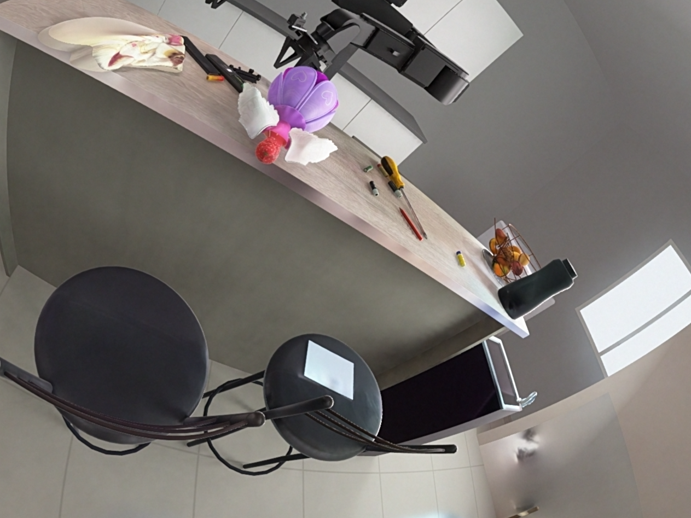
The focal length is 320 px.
(1) For this image, determine the depth of the white paper at pixel [316, 368]. (in inches) Digits only.
Solution: 27.9
(2) At what distance from the camera does the dark container at pixel [511, 298] appear? (in inches) Digits only.
Solution: 35.3
(3) Tell me how far into the scene the purple fairy toy at pixel [297, 91] sits, measured from the camera. (in inches) Digits only.
Solution: 20.2
(4) What's the range from the camera to the yellow screwdriver at pixel [393, 172]? (in inches) Digits only.
Solution: 32.8
(5) what depth is the bar stool at pixel [102, 332] at
(in inches) Digits only.
Solution: 16.9
(6) Estimate the distance that separates the yellow screwdriver at pixel [393, 172] and the point at [421, 442]. (in inches) Digits only.
Solution: 46.4
(7) I'd like the distance from the camera to the point at [51, 221]. (in inches) Digits only.
Solution: 27.4
(8) Checking: how far is the point at [10, 137] from my camera right now? (in inches) Digits only.
Solution: 18.9
